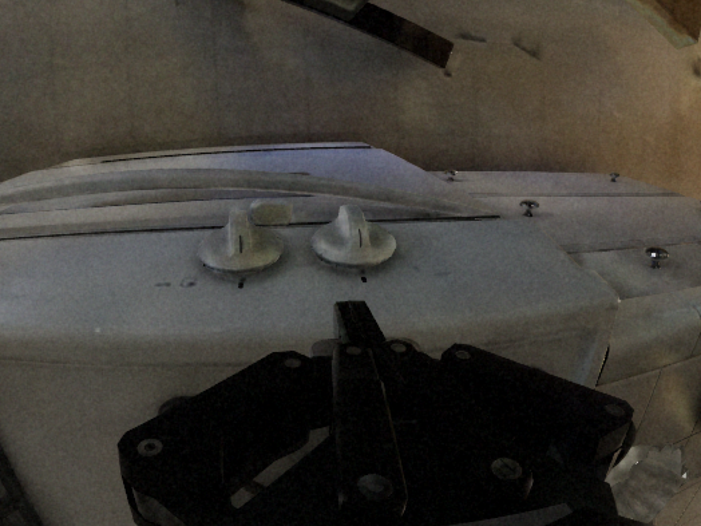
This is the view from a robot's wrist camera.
How much distance separates the camera from the point at column 199, row 279 in cm? Digits only.

26.6

Which is more close to camera, the point at column 577, row 329 or the point at column 56, row 131?

point at column 577, row 329

Depth to the point at column 145, row 133, please. Report lengths in cm. Digits only.

100.6

how far between the point at column 56, row 131 and the point at column 529, row 28
Report lengths in cm. Digits only.

134.0

nearer the camera? the point at column 565, row 435 or the point at column 46, row 291

point at column 565, row 435

